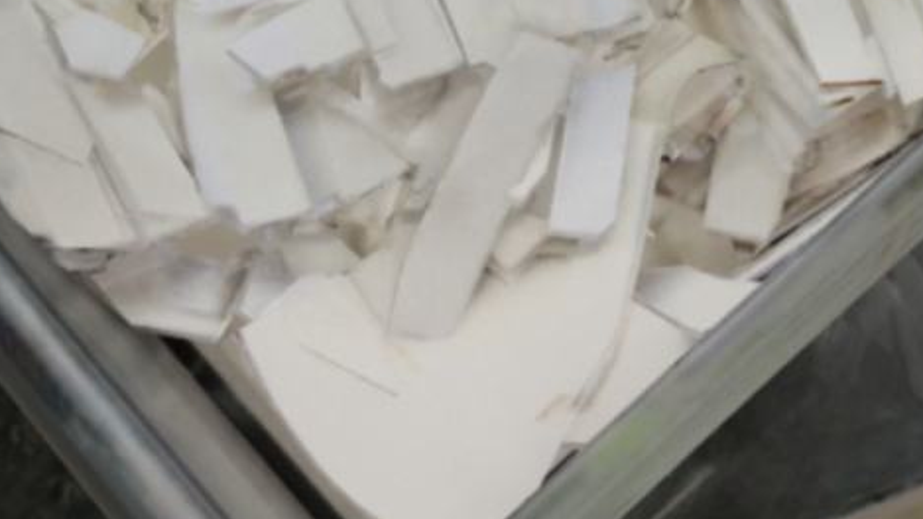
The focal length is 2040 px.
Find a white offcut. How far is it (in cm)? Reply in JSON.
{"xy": [479, 164], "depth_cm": 63.4}
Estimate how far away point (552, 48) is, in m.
0.641
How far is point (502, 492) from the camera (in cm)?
57.4
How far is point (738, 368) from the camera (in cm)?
51.6
